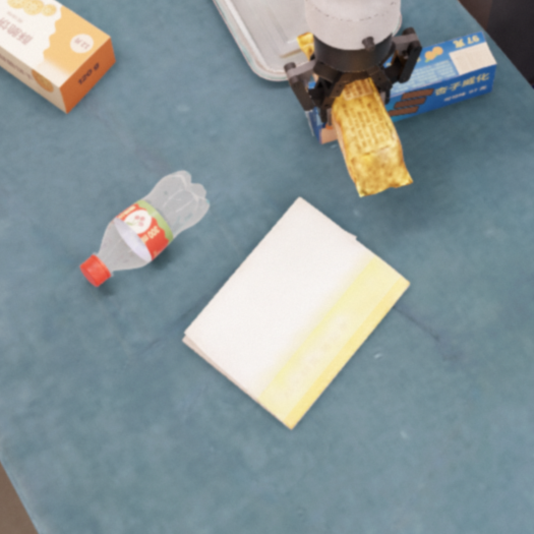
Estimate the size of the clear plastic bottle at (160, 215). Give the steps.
Real span ≈ 13.1 cm
Endpoints: (103, 263), (199, 184)
Span in the image = √((199 − 103)² + (263 − 184)²) = 124 px
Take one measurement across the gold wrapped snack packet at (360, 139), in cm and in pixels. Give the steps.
Real span ≈ 5.9 cm
Endpoints: (340, 147), (394, 128)
Span in the image = √((394 − 340)² + (147 − 128)²) = 57 px
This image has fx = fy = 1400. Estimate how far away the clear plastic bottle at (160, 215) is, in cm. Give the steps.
Depth = focal length × real span / span in the image = 1400 × 13.1 / 124 = 147.9 cm
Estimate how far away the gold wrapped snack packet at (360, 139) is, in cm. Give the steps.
Depth = focal length × real span / span in the image = 1400 × 5.9 / 57 = 144.9 cm
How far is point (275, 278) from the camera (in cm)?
145.2
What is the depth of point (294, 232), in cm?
147.4
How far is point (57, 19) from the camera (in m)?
1.587
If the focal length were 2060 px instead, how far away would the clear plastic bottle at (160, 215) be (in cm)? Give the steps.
Depth = focal length × real span / span in the image = 2060 × 13.1 / 124 = 217.6 cm
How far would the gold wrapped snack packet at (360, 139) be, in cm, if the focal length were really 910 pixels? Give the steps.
Depth = focal length × real span / span in the image = 910 × 5.9 / 57 = 94.2 cm
